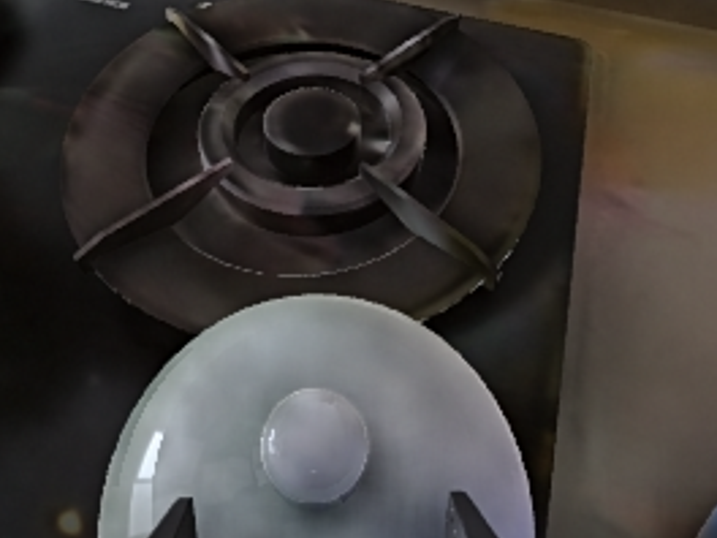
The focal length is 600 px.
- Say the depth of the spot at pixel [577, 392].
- Roughly 30.4 centimetres from the viewpoint.
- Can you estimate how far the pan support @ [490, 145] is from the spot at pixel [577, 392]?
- Best guess: 12.6 centimetres.
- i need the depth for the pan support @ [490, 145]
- Looks like 31.8 centimetres.
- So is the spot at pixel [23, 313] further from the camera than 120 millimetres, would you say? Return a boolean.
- true
